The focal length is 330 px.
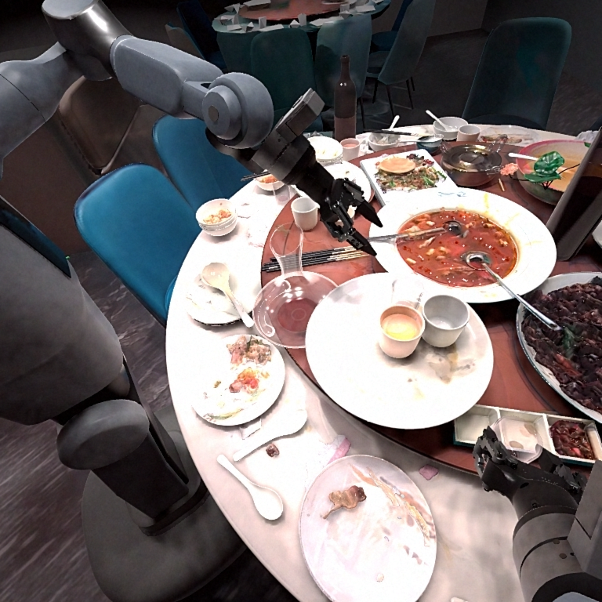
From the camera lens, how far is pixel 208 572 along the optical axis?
0.966 metres

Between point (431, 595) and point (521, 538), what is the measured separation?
340mm

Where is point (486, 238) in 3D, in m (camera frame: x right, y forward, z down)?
(0.429, 0.769, -0.144)

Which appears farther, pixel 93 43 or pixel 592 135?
pixel 592 135

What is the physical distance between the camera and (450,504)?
542 millimetres

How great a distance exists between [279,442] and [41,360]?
0.406 meters

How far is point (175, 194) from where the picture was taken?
1.301 m

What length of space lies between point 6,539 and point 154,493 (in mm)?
927

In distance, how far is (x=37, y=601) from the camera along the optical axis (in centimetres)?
112.8

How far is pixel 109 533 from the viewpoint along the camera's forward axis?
1.003 metres

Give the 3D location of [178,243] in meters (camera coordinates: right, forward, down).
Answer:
(-0.523, 1.415, -0.245)

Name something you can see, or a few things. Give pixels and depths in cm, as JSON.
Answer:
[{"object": "white cup", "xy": [452, 318], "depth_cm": 58.4}, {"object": "white spoon", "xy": [262, 502], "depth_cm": 56.8}, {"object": "clear glass decanter", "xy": [285, 296], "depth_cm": 65.6}, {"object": "dark wine bottle", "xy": [344, 90], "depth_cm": 114.1}, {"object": "white plate", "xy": [354, 558], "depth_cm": 50.6}, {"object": "metal serving utensil", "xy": [554, 326], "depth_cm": 54.2}]

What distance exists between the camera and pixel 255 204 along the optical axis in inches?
44.60

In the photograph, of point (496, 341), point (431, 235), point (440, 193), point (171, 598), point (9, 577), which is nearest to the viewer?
point (496, 341)

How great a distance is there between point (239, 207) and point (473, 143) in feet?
2.755

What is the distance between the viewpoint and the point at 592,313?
642 millimetres

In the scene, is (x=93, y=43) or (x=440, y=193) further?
(x=440, y=193)

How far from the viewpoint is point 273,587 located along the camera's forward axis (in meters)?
1.087
